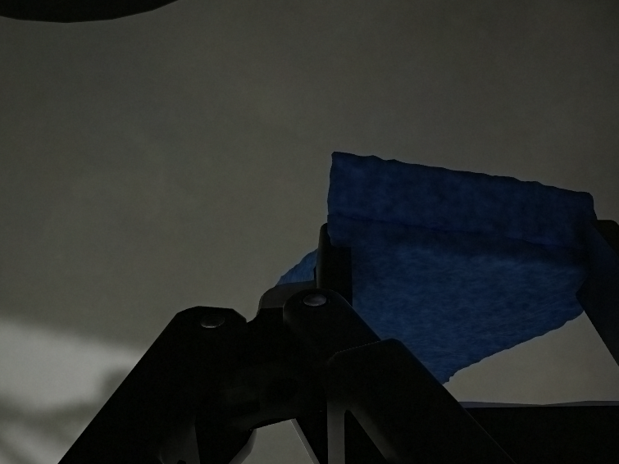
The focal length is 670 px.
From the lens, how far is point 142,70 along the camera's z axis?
0.504 meters

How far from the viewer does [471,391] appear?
16.87 inches

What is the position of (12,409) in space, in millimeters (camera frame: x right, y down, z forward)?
(-165, 99, 379)

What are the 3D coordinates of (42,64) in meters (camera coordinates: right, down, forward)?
(-0.192, -0.121, 0.492)

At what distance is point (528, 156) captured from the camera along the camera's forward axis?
1.736ft

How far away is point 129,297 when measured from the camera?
42.1cm

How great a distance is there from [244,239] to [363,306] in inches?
11.22

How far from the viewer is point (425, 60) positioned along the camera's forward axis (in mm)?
559

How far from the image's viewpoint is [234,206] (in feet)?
1.520

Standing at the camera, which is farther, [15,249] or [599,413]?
[15,249]

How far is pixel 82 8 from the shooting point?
0.252m

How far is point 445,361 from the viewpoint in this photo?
0.210 metres

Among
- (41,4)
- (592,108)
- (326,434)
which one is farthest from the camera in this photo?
(592,108)

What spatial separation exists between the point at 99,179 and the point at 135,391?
1.240 feet

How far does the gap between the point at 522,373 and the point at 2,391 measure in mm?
320

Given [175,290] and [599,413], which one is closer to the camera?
[599,413]

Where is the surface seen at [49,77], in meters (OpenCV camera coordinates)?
(-0.185, -0.110, 0.487)

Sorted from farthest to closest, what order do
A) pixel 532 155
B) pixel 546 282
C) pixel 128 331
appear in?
pixel 532 155 > pixel 128 331 > pixel 546 282

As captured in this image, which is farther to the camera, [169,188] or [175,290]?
[169,188]

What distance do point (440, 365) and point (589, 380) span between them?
28.2cm

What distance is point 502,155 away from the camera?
0.525m

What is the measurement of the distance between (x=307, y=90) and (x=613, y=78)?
28.4cm

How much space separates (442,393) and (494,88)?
508mm
